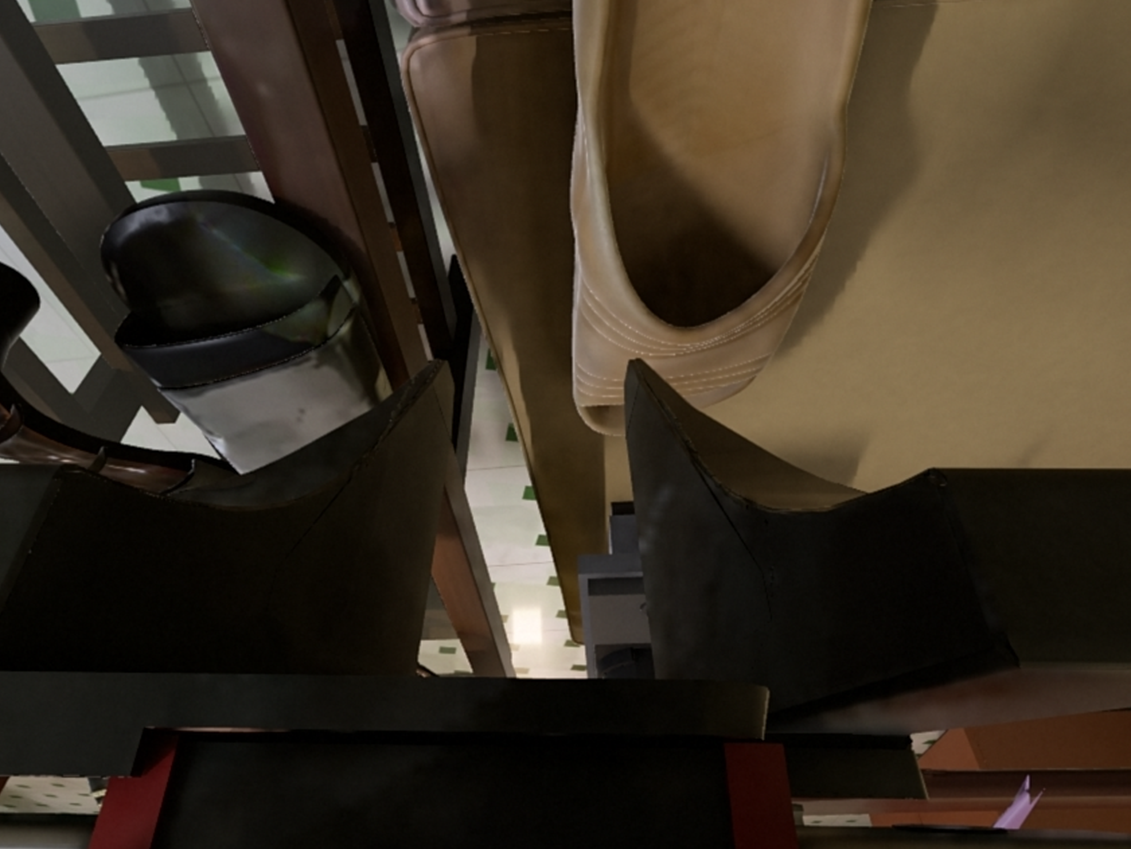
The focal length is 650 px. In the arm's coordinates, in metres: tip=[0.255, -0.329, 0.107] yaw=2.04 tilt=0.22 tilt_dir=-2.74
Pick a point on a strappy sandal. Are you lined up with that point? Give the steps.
Strappy sandal: at (180, 273)
Spot straight below the gripper: (540, 56)
Error right in the picture ≈ -0.120 m
Error up in the picture ≈ -0.030 m
Picture right, in the arm's axes = (cos(yaw), sin(yaw)) = (cos(2.04), sin(2.04)) = (-0.452, 0.892)
Picture up, in the arm's axes = (-sin(yaw), cos(yaw)) = (-0.892, -0.452)
Move = error right · picture right + error up · picture up = -0.120 · (-0.452, 0.892) + (-0.030) · (-0.892, -0.452) = (0.081, -0.093) m
Goal = tip + move = (0.255, -0.329) + (0.081, -0.093) = (0.336, -0.422) m
Distance to move = √(0.081² + (-0.093)²) = 0.123 m
Lined up (within 0.02 m)? 0.123 ≥ 0.02, so no
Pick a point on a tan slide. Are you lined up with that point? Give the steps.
Tan slide: at (693, 43)
Spot straight below the gripper: (540, 56)
Error right in the picture ≈ 0.055 m
Error up in the picture ≈ 0.016 m
Picture right, in the arm's axes = (cos(yaw), sin(yaw)) = (cos(2.04), sin(2.04)) = (-0.452, 0.892)
Picture up, in the arm's axes = (-sin(yaw), cos(yaw)) = (-0.892, -0.452)
Move = error right · picture right + error up · picture up = 0.055 · (-0.452, 0.892) + 0.016 · (-0.892, -0.452) = (-0.039, 0.042) m
Goal = tip + move = (0.255, -0.329) + (-0.039, 0.042) = (0.216, -0.287) m
Distance to move = √((-0.039)² + 0.042²) = 0.057 m
Lined up (within 0.02 m)? 0.057 ≥ 0.02, so no
